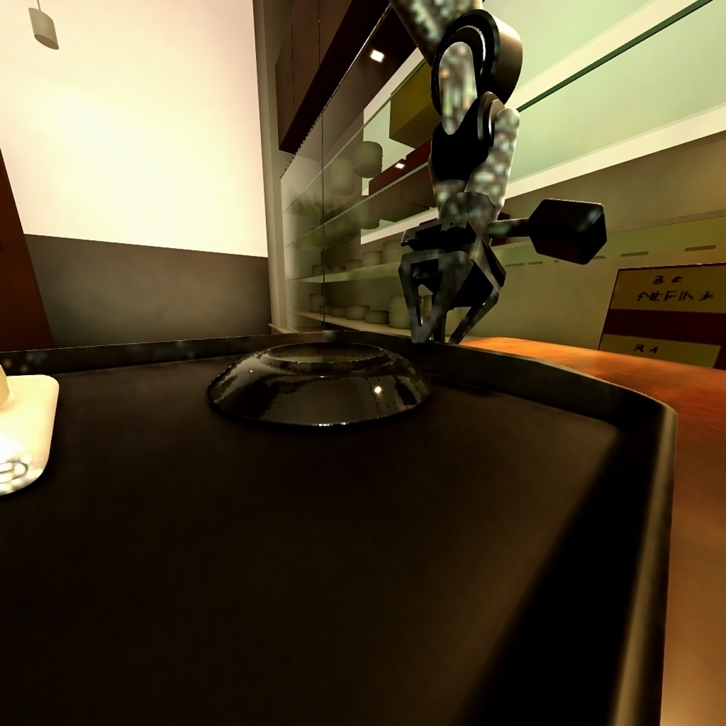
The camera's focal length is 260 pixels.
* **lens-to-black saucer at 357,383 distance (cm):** 13.6
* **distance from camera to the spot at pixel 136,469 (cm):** 8.9
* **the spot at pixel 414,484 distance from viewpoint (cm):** 8.6
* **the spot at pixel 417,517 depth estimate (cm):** 7.3
